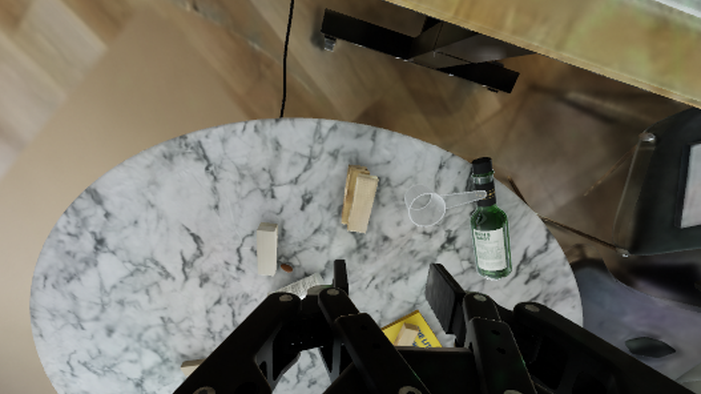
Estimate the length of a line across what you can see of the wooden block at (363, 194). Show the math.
Actual span: about 7.7 cm
Edge pixels: (356, 231), (368, 174)
Span in pixels = sqrt((368 - 356)^2 + (231 - 174)^2) = 58 px
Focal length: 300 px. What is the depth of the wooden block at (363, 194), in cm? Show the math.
Distance = focal length * actual span / span in pixels = 300 * 7.7 / 58 = 39.8 cm
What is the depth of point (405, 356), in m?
0.09
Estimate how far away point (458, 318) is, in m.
0.13
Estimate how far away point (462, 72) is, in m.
0.88
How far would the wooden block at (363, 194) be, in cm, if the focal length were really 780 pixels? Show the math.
Distance = focal length * actual span / span in pixels = 780 * 7.7 / 58 = 103.6 cm
